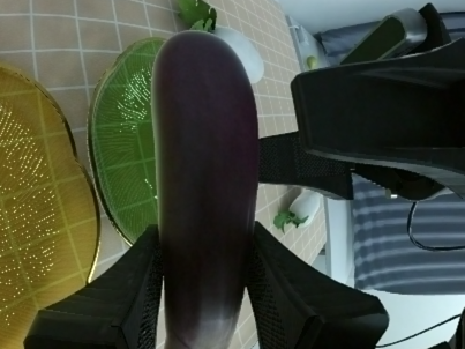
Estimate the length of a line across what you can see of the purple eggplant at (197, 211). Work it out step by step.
Actual span ~ 3.5 cm
Edge pixels: (158, 213), (256, 209)
Span in pixels = sqrt((256 - 158)**2 + (213 - 209)**2) = 98 px
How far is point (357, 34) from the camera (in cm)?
84.5
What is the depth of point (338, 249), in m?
1.061
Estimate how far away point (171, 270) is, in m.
0.095
